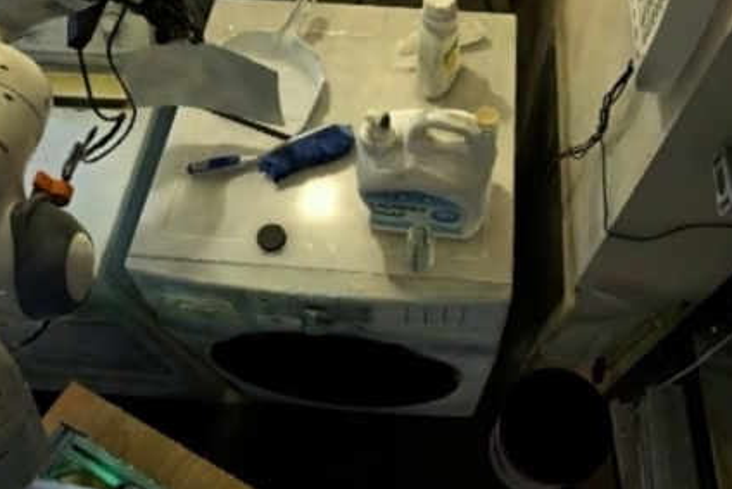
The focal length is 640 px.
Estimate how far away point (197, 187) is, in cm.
120.1
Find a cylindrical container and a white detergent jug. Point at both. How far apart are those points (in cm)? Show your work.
Cylindrical container: pixel (539, 420), depth: about 148.9 cm
White detergent jug: pixel (458, 170), depth: about 99.6 cm
Difference across the image: about 60.1 cm
Depth difference = 148.9 - 99.6 = 49.3 cm
Straight-line distance = sqrt(difference across the image^2 + depth difference^2) = sqrt(60.1^2 + 49.3^2) = 77.7 cm
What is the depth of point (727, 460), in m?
1.033
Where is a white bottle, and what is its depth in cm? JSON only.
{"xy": [430, 64], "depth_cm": 122.1}
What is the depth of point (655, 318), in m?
1.258
